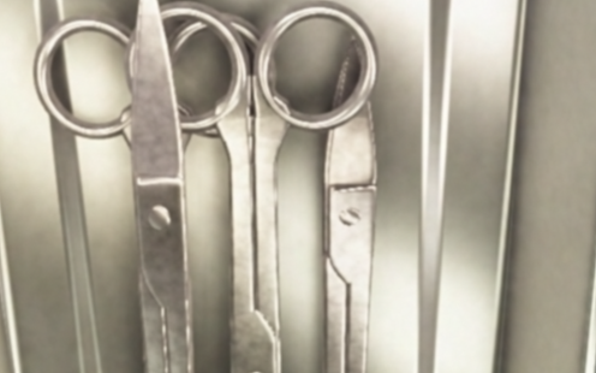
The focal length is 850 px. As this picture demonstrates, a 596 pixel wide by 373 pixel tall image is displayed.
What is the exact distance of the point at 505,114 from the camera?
207mm

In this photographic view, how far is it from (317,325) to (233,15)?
81 mm

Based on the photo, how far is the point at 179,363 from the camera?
0.20m

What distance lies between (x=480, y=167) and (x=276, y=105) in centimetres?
5.5

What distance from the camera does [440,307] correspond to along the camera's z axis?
0.22 metres

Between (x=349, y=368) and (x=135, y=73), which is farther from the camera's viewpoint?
(x=349, y=368)

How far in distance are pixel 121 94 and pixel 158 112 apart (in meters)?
0.02

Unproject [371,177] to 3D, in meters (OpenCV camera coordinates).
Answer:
(0.017, -0.002, 0.201)

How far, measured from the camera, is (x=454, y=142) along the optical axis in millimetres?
208

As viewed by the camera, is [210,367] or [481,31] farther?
[210,367]

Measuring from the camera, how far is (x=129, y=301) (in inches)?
8.39

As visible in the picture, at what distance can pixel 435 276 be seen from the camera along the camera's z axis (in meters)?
0.22

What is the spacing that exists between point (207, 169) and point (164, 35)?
0.123 feet

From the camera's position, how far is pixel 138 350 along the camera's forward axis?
0.22 metres

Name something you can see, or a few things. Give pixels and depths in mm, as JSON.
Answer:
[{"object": "silver scissors", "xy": [94, 132], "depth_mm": 193}]

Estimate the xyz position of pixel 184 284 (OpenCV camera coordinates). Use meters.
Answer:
(-0.026, 0.023, 0.196)

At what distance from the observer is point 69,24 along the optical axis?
0.19 m
